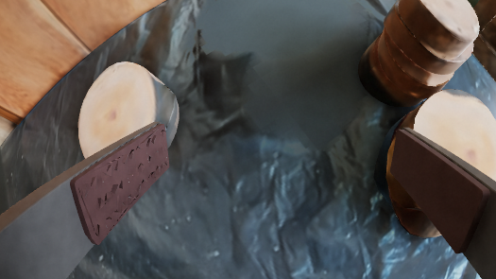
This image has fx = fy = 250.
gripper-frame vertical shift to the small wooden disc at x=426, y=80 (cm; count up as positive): +2.8
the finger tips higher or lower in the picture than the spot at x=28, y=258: higher
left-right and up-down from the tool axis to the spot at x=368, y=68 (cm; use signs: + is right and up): [+6.2, +3.1]
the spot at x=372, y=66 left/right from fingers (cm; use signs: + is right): +6.4
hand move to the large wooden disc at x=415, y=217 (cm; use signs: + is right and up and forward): [+8.1, -5.1, +1.9]
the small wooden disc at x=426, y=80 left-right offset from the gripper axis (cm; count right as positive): +9.1
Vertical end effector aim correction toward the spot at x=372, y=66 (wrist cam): up
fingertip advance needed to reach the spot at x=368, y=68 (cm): 8.4
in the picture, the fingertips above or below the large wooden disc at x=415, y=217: above
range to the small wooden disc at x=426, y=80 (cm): 13.5
